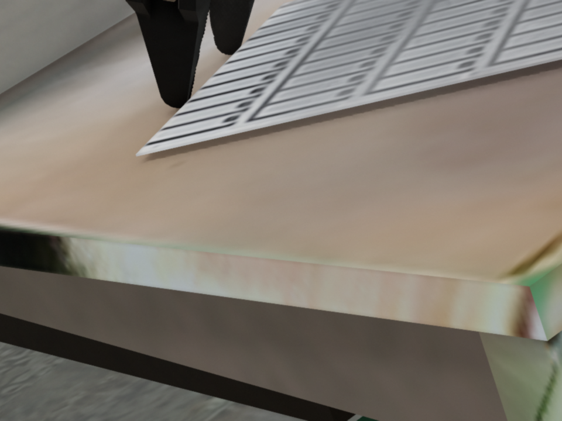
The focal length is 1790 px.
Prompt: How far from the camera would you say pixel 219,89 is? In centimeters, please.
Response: 49.6

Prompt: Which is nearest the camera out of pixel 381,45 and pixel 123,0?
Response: pixel 381,45

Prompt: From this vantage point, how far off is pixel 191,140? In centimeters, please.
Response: 45.9

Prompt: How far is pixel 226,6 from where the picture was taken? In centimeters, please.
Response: 53.1

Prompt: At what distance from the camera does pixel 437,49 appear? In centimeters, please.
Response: 45.8

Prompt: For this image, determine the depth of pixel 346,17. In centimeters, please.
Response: 52.1

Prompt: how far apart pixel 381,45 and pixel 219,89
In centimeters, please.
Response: 4.8

